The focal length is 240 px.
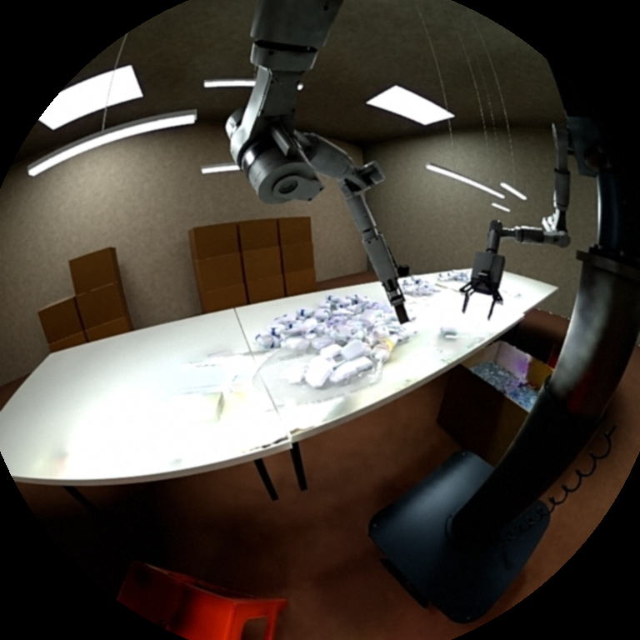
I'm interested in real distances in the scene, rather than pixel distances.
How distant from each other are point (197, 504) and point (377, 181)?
4.493 ft

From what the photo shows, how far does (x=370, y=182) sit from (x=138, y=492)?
1.59 meters

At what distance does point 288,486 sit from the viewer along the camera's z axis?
91.2 centimetres

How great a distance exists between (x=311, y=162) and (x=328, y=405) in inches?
15.95

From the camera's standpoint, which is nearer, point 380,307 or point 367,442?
point 380,307

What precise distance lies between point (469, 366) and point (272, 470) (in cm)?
116.4

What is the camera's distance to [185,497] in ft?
2.59

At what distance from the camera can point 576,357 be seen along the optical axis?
0.20m

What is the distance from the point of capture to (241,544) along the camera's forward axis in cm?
61.5

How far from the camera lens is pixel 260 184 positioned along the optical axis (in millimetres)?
188

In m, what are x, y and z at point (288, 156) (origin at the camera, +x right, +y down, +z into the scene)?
(-0.028, -0.147, 0.178)

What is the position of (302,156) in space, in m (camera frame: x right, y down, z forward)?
(-0.016, -0.155, 0.189)

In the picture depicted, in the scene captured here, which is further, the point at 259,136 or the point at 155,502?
the point at 155,502

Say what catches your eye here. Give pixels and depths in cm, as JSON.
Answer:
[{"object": "clear plastic bag", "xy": [296, 385], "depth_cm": 43.4}]

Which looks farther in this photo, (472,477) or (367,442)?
(367,442)

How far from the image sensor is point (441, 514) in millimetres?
516

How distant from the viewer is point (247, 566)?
52.5 cm

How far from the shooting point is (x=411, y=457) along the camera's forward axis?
1.00 metres
